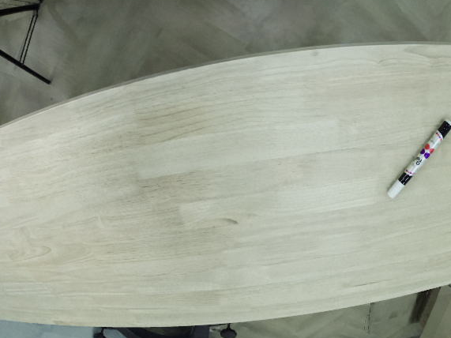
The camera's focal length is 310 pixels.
To point right at the spot at (372, 124), I need to shift fifteen centimetres to the right and two centimetres up.
The spot at (378, 200) lies ahead of the gripper tips, along the gripper axis, by thirty-six centimetres.
The separation between the fingertips and the spot at (255, 140) measures thirty-four centimetres.
The arm's lateral step to align the jaws with the spot at (378, 200) is eighteen centimetres to the right.
